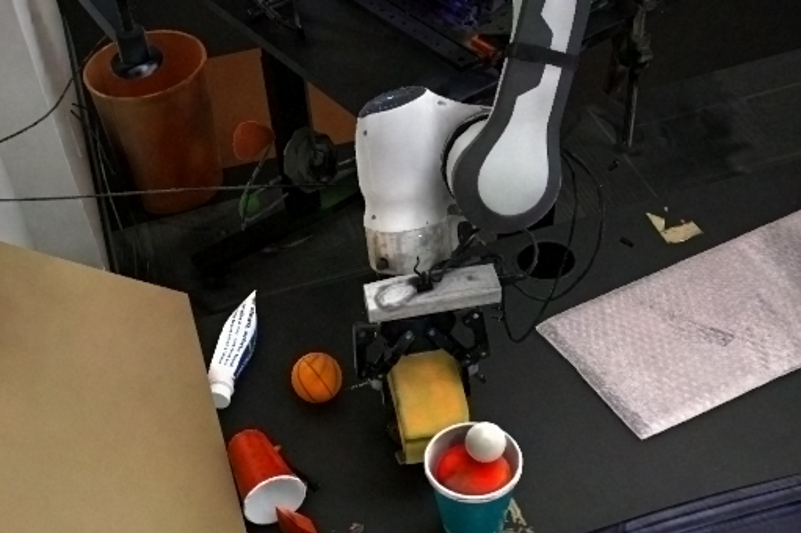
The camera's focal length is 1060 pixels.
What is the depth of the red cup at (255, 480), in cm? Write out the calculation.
Physical size: about 6.1 cm
Opposite edges: (240, 493), (282, 459)
Size in pixels = sqrt((282 - 240)^2 + (493 - 459)^2) = 54 px
Depth = focal length * physical size / size in pixels = 1060 * 6.1 / 54 = 119.7 cm
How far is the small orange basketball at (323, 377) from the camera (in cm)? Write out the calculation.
Physical size: about 5.9 cm
Opposite edges: (291, 377), (341, 377)
Size in pixels = 341 - 291 = 50 px
Depth = focal length * physical size / size in pixels = 1060 * 5.9 / 50 = 125.1 cm
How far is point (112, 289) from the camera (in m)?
1.30
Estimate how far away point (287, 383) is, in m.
1.33
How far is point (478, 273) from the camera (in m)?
1.06
